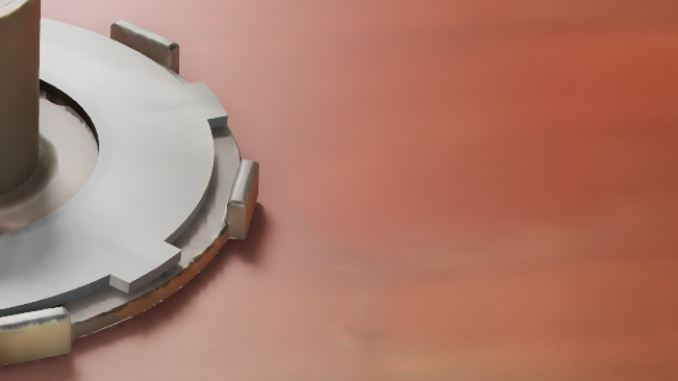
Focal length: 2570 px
How far off is the steel clutch ring at pixel (130, 218) from whoever took this picture, in meters? Leave out the unit. -> 0.35
How far off is the point at (250, 207) from whoever took this picture, in meters? Leave out the unit. -> 0.35
How far off is the point at (31, 179) from whoever took this picture, in meters? Leave out the unit. -> 0.36
How far off is the point at (186, 118) from whoever took this picture, in meters? Leave out the unit. -> 0.37
How far off is the point at (164, 39) from whoever took this picture, in meters? Leave out the unit. -> 0.39
